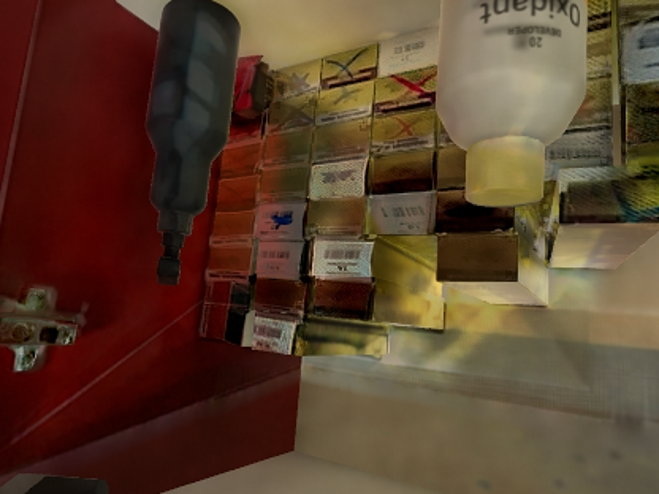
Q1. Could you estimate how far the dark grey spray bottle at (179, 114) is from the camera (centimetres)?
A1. 29.7cm.

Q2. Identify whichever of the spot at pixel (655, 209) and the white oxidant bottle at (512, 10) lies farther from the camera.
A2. The spot at pixel (655, 209).

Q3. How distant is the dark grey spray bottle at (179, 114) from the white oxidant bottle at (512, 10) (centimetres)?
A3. 19.6cm.

